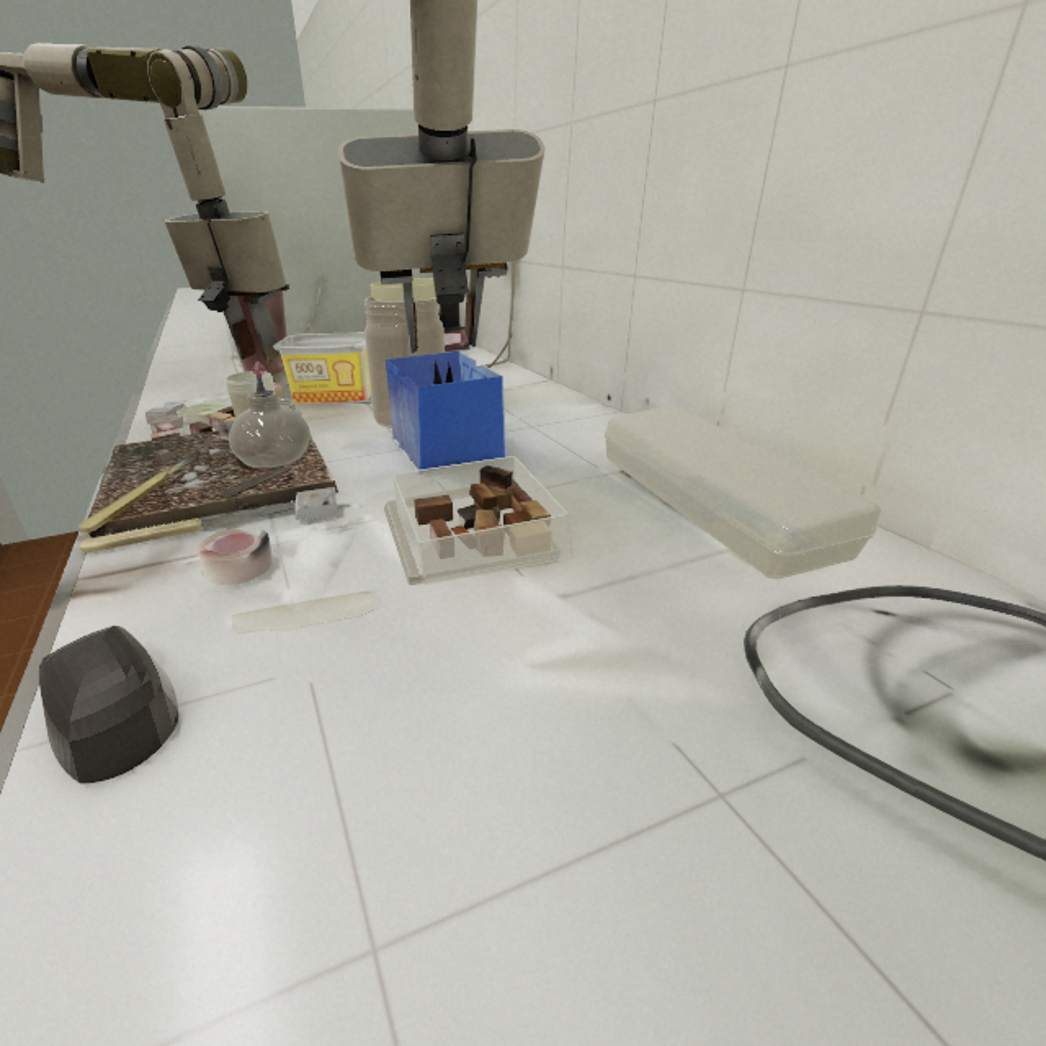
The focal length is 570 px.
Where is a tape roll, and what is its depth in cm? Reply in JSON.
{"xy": [241, 556], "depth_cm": 40.9}
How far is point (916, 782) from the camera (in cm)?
22.6
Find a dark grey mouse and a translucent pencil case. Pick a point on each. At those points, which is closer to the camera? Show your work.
Dark grey mouse: pixel (116, 700), depth ~ 28.0 cm
Translucent pencil case: pixel (687, 451), depth ~ 49.6 cm
Depths: 28.0 < 49.6
Closer: dark grey mouse
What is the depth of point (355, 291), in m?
1.089
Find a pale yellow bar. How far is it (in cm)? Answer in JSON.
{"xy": [126, 540], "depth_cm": 46.7}
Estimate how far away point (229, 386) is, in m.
0.692
